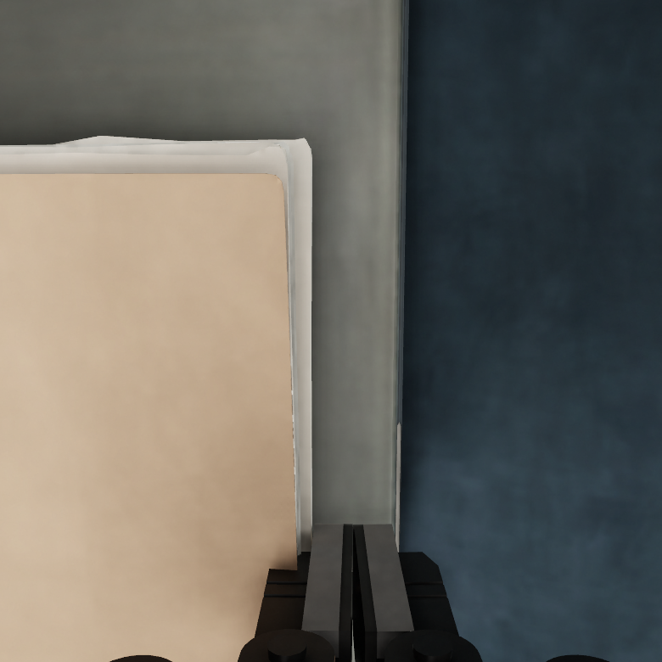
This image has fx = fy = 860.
[INFO] alignment offset from the tool axis to pixel x=349, y=238: 1 mm to the left / 58 mm up.
[INFO] pixel x=493, y=26 target offset from the jaw tips: 27 mm to the right / 97 mm up / 37 mm forward.
[INFO] forward reach from the fingertips to pixel x=349, y=238: 25 mm.
